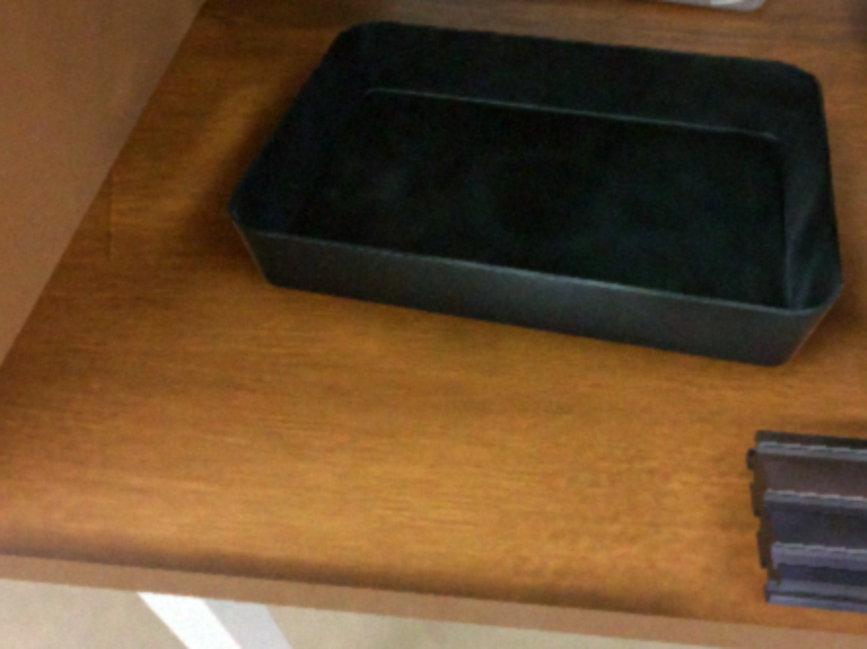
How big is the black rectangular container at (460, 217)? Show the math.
True size ~ 27.5 cm
Edge pixels: (270, 133), (837, 224)
Size in the image = sqrt((837 - 270)**2 + (224 - 133)**2) = 574 px
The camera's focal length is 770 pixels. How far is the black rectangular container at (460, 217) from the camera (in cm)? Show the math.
Distance = focal length * true size / size in the image = 770 * 27.5 / 574 = 36.9 cm
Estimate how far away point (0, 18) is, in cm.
34.6
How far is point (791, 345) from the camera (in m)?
0.320
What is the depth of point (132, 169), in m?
0.439
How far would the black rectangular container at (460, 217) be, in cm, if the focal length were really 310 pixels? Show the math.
Distance = focal length * true size / size in the image = 310 * 27.5 / 574 = 14.9 cm
